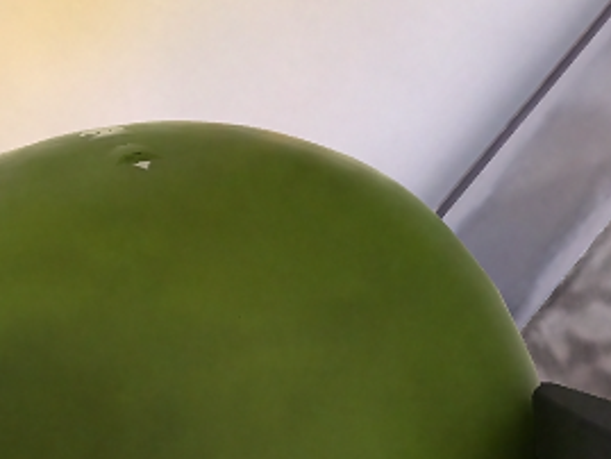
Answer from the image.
Q: How far is pixel (257, 107) from me, looking through this camera (inches)?
A: 10.7
Q: What's the distance to pixel (271, 112) from the camera position (inches)?
A: 10.7
Q: How far away does pixel (239, 394) sit from the point where this was shot (inches)?
A: 3.0
Q: Which is nearest the camera out of pixel (582, 126) and pixel (366, 287)?
A: pixel (366, 287)
Q: Would you say pixel (509, 37) sits under 5 in away from the camera? Return a boolean.
A: false
Q: Tell me the distance between the camera and pixel (10, 353). Answer in inches.
A: 3.0
